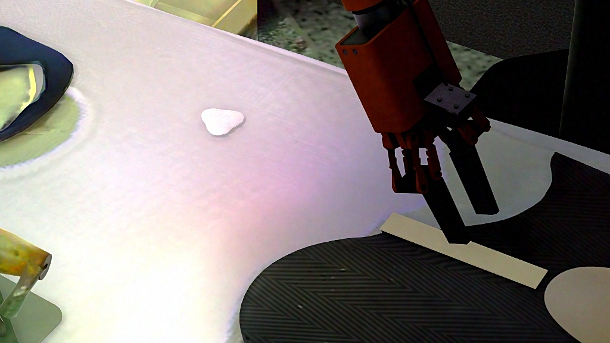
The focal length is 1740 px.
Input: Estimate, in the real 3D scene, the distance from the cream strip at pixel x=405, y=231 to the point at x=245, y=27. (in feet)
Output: Approx. 3.0 ft
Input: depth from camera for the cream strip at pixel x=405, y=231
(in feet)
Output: Approx. 4.9 ft
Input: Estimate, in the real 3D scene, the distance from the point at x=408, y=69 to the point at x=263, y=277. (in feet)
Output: Approx. 0.7 ft
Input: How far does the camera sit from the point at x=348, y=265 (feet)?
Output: Approx. 4.8 ft
